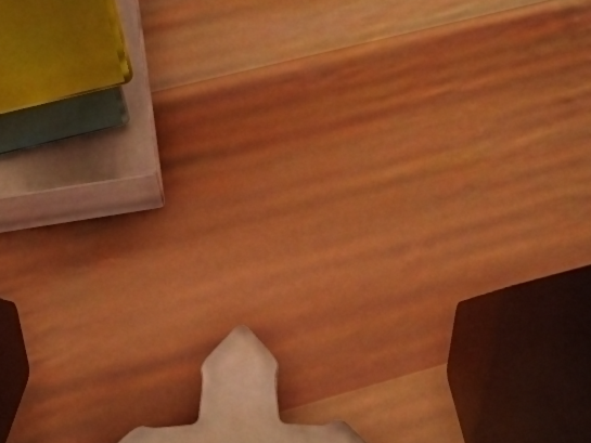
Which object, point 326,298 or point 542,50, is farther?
point 542,50

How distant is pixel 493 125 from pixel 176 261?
6.1 cm

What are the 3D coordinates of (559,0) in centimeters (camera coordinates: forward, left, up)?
(15.8, -5.1, 4.3)

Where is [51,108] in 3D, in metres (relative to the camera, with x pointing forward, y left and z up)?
(0.116, 0.036, 0.016)

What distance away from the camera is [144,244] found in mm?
132

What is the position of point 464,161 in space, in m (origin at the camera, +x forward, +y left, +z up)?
(0.141, -0.029, 0.010)

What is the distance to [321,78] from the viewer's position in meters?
0.15

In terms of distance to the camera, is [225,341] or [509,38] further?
[509,38]

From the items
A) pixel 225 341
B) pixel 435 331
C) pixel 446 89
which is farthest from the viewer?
pixel 446 89

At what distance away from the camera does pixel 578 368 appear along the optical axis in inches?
2.43

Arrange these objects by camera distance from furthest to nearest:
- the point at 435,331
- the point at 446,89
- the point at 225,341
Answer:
1. the point at 446,89
2. the point at 435,331
3. the point at 225,341

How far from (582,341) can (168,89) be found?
0.331 feet

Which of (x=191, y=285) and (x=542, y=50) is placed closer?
(x=191, y=285)

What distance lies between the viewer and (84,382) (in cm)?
12.1

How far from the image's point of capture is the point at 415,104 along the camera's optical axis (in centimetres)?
14.6

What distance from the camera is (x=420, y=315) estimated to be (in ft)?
0.42

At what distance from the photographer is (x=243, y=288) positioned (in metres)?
0.13

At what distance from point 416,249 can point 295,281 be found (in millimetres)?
21

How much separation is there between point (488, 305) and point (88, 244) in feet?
0.24

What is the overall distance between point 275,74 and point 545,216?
0.05m

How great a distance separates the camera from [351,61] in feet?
0.49

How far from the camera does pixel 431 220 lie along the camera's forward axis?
0.14 metres

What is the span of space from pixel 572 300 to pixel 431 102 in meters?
0.09
